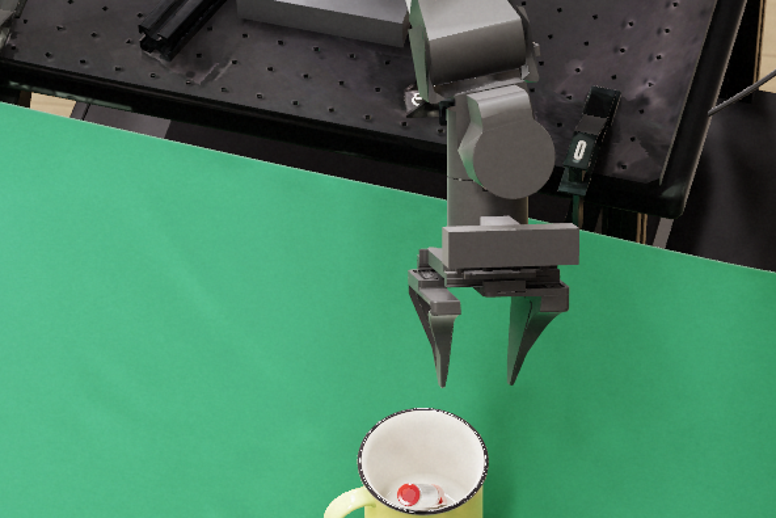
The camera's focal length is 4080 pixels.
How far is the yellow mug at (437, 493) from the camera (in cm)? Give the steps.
Physical size ~ 9.9 cm
Opposite edges: (357, 466), (482, 509)
Size in the image = sqrt((482 - 357)**2 + (509 - 466)**2) = 132 px
Distance = focal length * physical size / size in the image = 4080 * 9.9 / 132 = 306.0 cm
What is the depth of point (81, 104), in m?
4.05
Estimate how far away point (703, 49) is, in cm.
332.9
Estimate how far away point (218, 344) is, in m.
3.15
